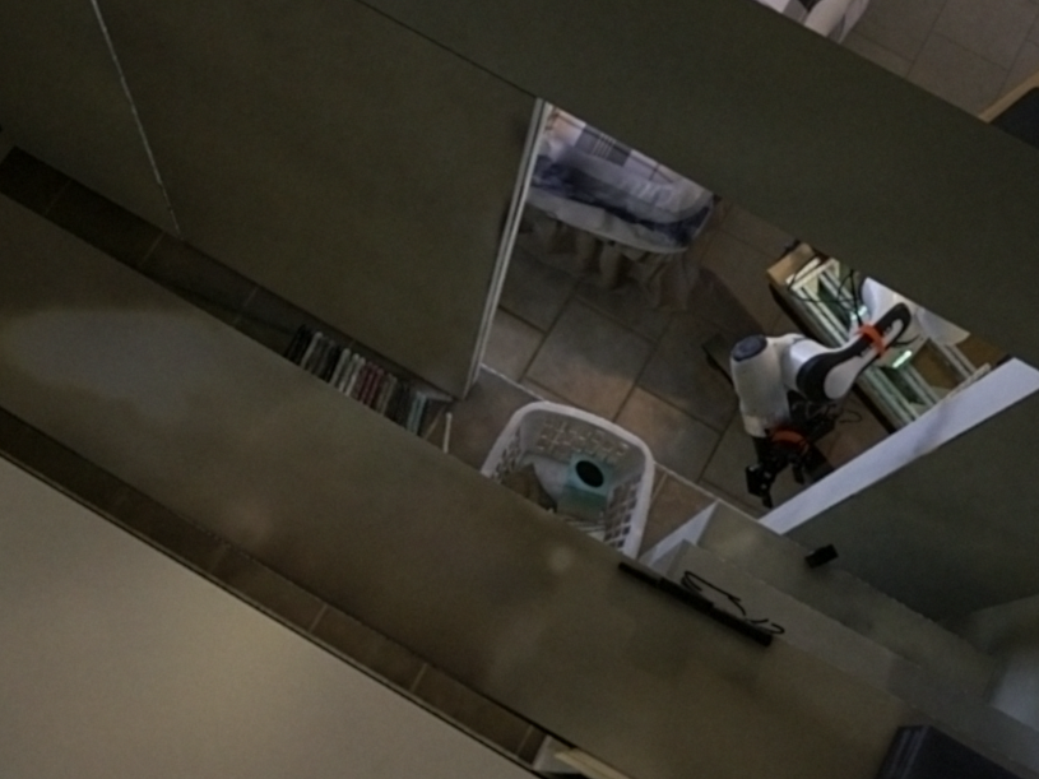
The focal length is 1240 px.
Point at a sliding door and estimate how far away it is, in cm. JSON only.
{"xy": [358, 213], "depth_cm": 262.2}
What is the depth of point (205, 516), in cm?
199.3
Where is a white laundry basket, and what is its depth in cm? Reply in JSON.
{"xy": [532, 423], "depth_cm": 322.1}
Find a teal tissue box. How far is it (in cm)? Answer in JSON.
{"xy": [576, 499], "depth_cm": 322.0}
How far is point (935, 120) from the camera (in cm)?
144.9
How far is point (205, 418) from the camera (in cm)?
203.9
